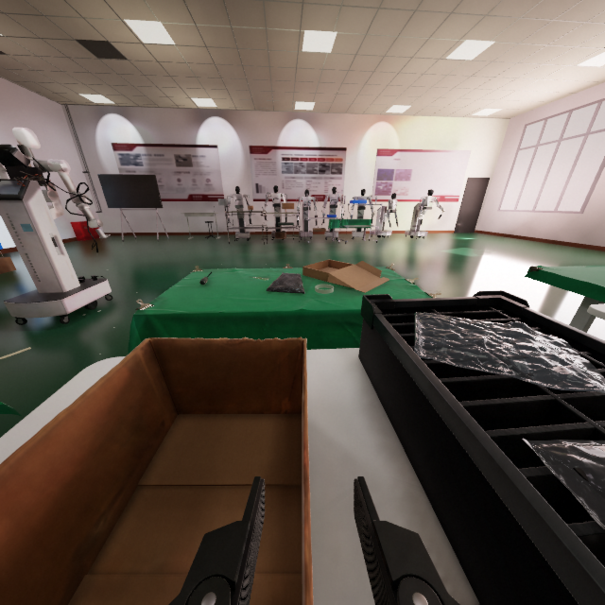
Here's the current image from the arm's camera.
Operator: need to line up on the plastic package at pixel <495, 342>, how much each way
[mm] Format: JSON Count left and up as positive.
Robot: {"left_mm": -288, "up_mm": 34}
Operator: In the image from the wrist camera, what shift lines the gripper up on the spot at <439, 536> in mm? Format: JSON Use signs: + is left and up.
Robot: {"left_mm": -151, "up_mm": -170}
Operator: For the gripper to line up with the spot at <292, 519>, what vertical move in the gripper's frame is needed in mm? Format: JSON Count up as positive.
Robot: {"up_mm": -161}
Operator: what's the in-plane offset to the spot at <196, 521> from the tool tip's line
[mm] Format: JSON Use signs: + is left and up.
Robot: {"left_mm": 128, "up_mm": -161}
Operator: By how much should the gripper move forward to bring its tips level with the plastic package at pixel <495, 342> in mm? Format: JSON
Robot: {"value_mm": 225}
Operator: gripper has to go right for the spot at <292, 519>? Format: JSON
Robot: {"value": false}
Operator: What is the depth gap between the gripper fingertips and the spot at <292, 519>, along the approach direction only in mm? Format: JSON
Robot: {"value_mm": 149}
